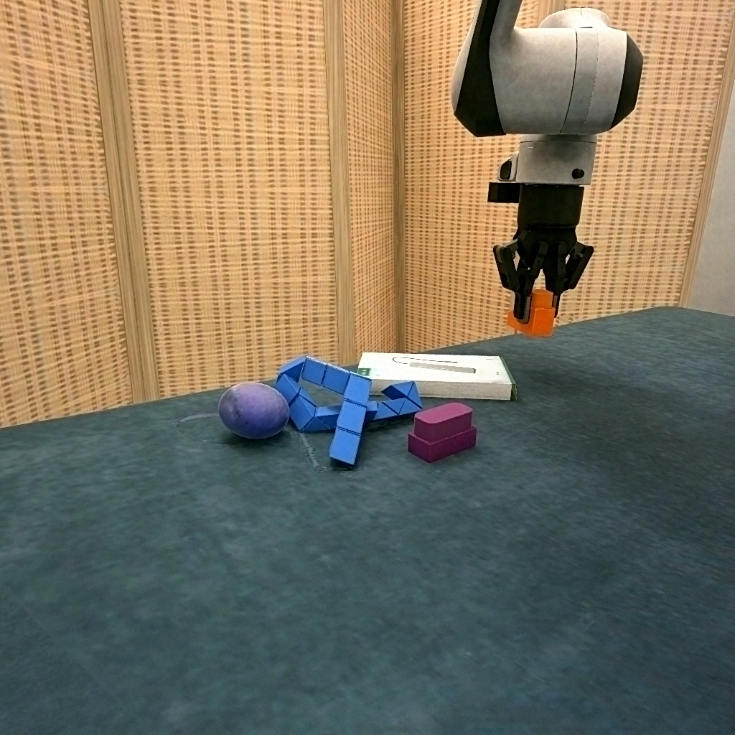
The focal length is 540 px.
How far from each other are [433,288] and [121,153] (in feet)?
3.138

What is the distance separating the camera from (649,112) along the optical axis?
1.376 metres

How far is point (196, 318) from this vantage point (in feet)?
4.138

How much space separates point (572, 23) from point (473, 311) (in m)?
1.081

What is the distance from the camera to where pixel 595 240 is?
146.2 cm

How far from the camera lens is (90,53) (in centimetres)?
102.9

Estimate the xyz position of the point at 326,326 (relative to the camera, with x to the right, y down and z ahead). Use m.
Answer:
(-0.102, -0.102, 1.364)

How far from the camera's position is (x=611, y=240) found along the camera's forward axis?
146.7 centimetres

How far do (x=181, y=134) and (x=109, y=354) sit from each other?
0.488 m

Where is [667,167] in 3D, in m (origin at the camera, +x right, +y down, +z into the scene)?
(0.786, -0.523, 1.424)

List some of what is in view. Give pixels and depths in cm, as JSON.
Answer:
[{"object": "magenta block", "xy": [451, 426], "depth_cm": 51.7}, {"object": "purple egg", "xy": [269, 409], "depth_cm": 53.3}, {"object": "blue snake puzzle", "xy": [295, 396], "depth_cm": 59.4}, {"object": "orange block", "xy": [537, 319], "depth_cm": 70.3}]

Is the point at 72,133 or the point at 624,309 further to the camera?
the point at 624,309

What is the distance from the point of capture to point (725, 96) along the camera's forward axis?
54.37 inches

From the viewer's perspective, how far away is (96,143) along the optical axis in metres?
1.066

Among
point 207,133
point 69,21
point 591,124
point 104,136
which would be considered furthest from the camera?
point 207,133

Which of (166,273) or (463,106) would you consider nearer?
(463,106)

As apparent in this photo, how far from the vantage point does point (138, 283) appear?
119.8 centimetres

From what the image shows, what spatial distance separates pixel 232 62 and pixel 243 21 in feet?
0.267
